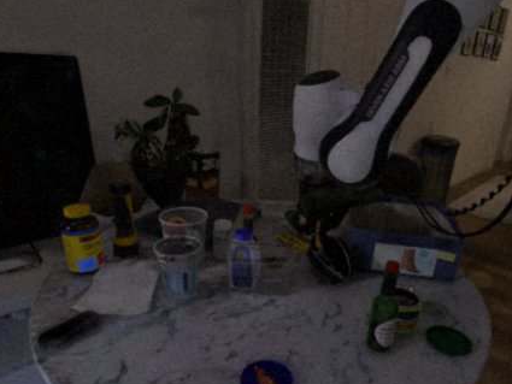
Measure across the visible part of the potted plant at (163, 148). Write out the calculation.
True size ≈ 25.4 cm
Opposite edges: (132, 163), (196, 134)
Size in the image = √((196 − 132)² + (163 − 134)²) = 70 px
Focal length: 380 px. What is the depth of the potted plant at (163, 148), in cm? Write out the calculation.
Depth = focal length × true size / size in the image = 380 × 25.4 / 70 = 137.9 cm
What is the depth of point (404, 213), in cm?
123.0
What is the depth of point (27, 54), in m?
1.151
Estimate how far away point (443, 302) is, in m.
0.885
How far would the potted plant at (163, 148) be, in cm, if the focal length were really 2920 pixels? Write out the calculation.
Depth = focal length × true size / size in the image = 2920 × 25.4 / 70 = 1059.5 cm
